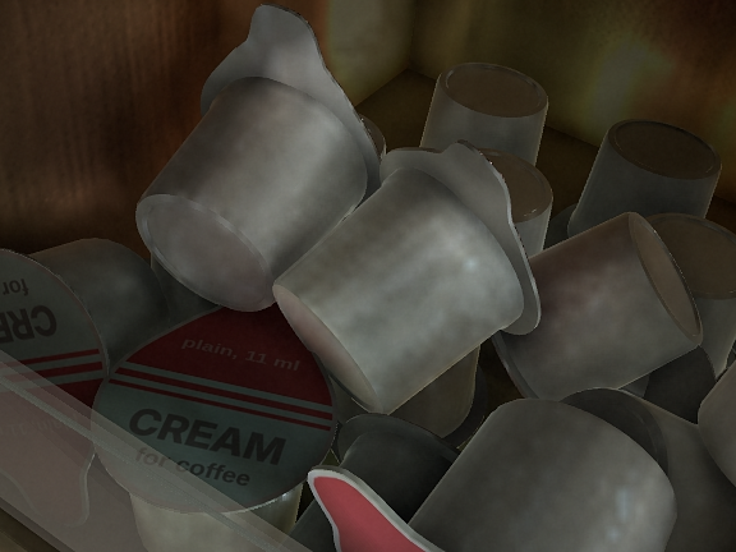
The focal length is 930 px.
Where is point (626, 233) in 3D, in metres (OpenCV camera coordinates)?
(0.042, -0.007, 0.147)

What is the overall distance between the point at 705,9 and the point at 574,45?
34mm

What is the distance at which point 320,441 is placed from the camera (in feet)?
0.433

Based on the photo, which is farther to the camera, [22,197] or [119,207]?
[119,207]

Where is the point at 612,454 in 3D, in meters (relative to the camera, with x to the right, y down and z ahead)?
(0.027, 0.020, 0.101)

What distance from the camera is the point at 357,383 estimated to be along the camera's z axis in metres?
0.134

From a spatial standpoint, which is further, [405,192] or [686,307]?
[686,307]

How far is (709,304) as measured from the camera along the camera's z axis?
0.536 feet

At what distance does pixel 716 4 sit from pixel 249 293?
0.133 m

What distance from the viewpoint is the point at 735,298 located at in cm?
16.4

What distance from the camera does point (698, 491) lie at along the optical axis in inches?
4.77

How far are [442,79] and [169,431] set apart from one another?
0.109 meters

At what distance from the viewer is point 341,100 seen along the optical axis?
0.141 m

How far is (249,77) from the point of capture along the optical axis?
147 mm

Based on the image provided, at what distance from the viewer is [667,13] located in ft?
0.705

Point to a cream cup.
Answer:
(409, 276)

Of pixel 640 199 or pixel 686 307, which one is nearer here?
pixel 686 307
